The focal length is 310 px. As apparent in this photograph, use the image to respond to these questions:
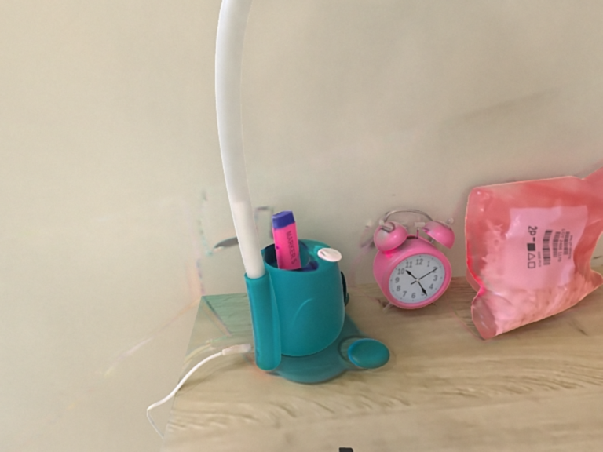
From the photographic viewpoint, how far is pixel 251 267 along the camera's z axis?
0.889 feet

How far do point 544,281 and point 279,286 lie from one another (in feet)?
0.993

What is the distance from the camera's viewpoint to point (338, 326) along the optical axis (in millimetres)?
339

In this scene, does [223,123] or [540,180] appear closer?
[223,123]

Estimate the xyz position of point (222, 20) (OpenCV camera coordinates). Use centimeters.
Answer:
(-4.7, -12.3, 18.5)

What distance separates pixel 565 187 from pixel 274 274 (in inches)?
13.57

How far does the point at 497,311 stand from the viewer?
35.0cm

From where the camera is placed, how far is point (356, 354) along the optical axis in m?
0.325

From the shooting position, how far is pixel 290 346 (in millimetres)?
321

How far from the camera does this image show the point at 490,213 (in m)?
0.354

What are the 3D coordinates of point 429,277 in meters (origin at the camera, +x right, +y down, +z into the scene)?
(0.152, 0.061, 0.367)

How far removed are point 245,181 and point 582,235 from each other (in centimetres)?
39.0

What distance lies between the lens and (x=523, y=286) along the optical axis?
351 millimetres

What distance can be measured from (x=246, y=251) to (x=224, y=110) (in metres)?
0.115

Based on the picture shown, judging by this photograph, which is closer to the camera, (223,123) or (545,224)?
(223,123)

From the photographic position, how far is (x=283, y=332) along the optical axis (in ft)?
1.028

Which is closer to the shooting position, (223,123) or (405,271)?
(223,123)
